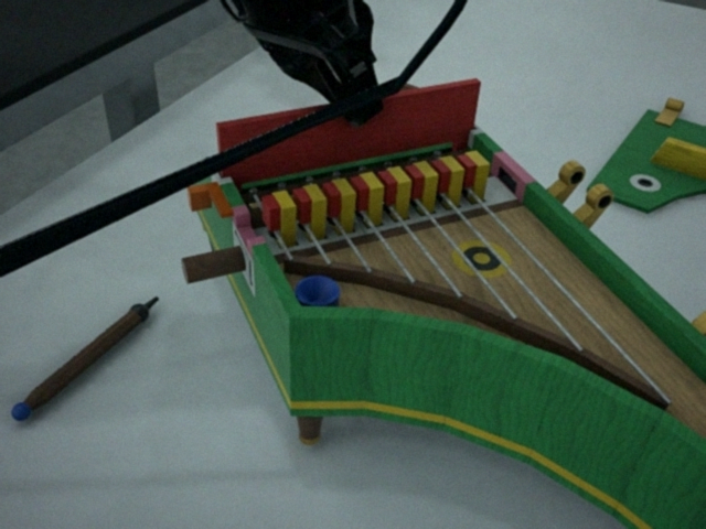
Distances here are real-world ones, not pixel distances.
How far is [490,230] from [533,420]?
0.388 feet

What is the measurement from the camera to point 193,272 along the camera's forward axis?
0.402 m

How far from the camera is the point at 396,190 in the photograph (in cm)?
42.4

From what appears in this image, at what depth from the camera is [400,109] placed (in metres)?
0.461

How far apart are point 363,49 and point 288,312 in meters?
0.126

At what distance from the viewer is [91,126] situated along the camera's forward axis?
7.059 ft

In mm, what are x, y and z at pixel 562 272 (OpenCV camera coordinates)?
(112, 4, 407)

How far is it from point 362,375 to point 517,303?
0.286 feet

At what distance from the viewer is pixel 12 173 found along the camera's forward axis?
1.954 meters

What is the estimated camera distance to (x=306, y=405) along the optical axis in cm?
39.3

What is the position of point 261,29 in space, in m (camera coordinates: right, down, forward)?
(-0.045, -0.117, 0.376)

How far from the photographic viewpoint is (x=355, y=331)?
35.9 cm

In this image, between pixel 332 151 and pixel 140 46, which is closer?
pixel 332 151

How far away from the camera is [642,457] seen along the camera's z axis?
329mm

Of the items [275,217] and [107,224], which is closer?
[107,224]

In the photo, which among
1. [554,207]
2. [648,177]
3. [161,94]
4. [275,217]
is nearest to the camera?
[275,217]

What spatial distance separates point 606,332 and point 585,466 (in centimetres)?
6.4

